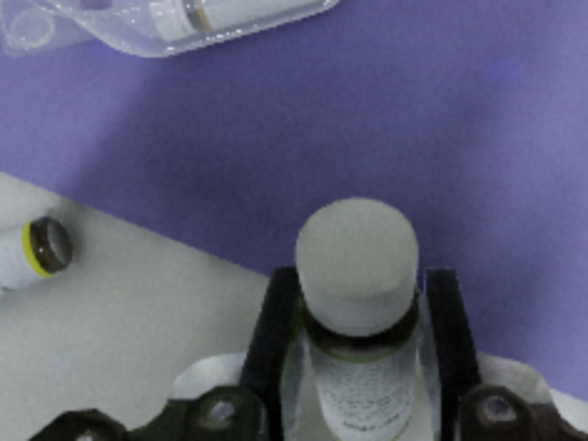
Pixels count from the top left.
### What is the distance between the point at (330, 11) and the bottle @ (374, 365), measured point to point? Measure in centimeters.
19.7 centimetres

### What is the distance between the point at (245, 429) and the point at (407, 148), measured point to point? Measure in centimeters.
17.7 centimetres

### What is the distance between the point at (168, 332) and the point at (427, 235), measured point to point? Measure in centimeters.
11.1 centimetres

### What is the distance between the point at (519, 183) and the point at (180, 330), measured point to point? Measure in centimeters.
15.1 centimetres

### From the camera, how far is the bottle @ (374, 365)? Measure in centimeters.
The depth is 11.5 centimetres.

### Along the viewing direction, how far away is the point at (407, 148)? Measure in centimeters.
Roughly 24.6 centimetres from the viewpoint.

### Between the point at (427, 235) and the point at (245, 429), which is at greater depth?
The point at (427, 235) is more distant.

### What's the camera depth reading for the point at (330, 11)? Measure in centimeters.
Its depth is about 26.4 centimetres.

